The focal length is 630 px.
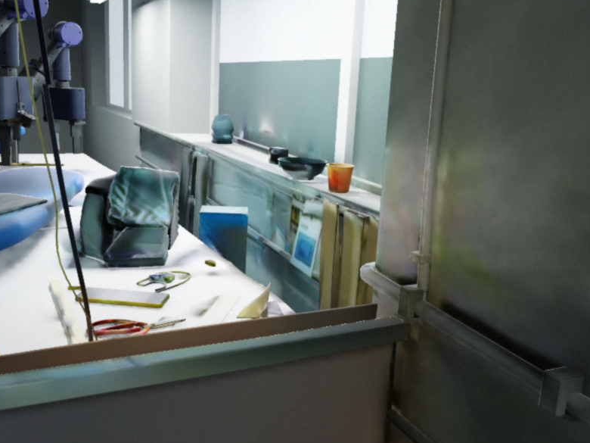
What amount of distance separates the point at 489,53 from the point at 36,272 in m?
1.071

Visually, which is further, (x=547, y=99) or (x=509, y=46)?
(x=509, y=46)

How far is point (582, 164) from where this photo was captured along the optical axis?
70.8 centimetres

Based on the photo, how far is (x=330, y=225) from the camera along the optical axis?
1.531 m

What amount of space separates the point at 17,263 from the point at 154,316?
1.567 ft

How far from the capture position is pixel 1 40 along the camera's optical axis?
123.5 centimetres

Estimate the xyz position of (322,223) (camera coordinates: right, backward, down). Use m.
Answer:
(0.069, -1.572, 0.006)

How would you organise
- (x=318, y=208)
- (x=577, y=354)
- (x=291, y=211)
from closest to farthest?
(x=577, y=354) < (x=318, y=208) < (x=291, y=211)

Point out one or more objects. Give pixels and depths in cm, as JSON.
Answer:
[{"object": "orange cup", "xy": [339, 170], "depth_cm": 164.4}, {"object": "bowl", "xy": [309, 168], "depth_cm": 181.3}]

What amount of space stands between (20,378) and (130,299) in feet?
1.705

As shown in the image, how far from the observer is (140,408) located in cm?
83.2

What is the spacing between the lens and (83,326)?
44.51 inches

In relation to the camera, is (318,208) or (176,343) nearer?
(176,343)

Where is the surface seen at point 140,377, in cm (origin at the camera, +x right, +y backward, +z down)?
(-19.2, -78.2, 19.4)

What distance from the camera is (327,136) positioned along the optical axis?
199.7 centimetres

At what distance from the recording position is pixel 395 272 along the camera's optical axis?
3.448ft

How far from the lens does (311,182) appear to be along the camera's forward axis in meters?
1.818

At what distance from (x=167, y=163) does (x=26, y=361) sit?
252.4 centimetres
